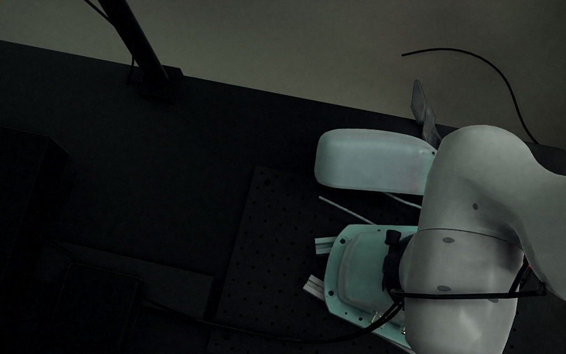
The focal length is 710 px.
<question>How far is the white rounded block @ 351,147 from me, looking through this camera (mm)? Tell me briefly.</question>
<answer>About 1049 millimetres.</answer>
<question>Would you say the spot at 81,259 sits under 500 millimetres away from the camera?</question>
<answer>No</answer>
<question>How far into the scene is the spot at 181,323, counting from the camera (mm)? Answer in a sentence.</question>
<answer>The spot at 181,323 sits about 1116 millimetres away.</answer>
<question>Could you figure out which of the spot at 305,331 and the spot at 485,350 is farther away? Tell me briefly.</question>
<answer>The spot at 305,331, by depth.</answer>
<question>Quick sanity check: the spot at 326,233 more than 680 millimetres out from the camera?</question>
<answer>Yes</answer>
